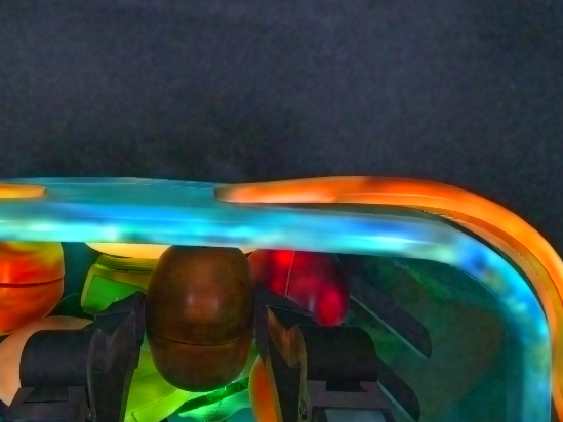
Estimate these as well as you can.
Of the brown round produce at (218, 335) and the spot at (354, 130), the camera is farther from the spot at (354, 130).
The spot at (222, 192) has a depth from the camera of 13.9 cm.
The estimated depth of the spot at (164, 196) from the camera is 14.1 cm.
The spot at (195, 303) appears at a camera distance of 18.4 cm.
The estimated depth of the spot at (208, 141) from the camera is 25.4 cm.
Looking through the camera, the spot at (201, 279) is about 18.5 cm away.
